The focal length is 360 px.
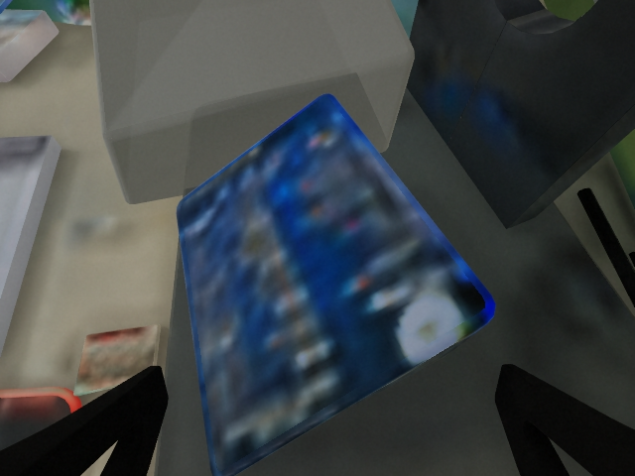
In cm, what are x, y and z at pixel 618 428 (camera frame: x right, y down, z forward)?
(5.8, 3.7, 7.0)

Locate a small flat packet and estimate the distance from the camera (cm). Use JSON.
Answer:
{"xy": [117, 352], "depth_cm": 14.5}

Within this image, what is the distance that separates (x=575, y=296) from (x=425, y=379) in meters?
0.072

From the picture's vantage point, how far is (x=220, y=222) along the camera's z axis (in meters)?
0.131

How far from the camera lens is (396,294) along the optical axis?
0.097m

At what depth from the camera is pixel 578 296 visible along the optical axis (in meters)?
0.147

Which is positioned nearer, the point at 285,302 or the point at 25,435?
the point at 285,302

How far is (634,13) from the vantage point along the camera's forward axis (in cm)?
8.6

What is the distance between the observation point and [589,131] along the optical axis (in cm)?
10.7

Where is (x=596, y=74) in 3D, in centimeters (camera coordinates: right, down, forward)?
(7.7, -4.5, 10.0)

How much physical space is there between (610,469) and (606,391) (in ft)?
0.279

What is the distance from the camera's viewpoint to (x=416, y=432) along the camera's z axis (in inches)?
5.03

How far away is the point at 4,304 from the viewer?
0.493 feet

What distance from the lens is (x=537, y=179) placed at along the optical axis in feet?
0.436

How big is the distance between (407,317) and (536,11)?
0.113 m

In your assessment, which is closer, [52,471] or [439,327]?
[52,471]

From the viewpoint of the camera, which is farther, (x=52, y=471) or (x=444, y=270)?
(x=444, y=270)

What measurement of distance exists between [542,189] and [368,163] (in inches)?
2.71
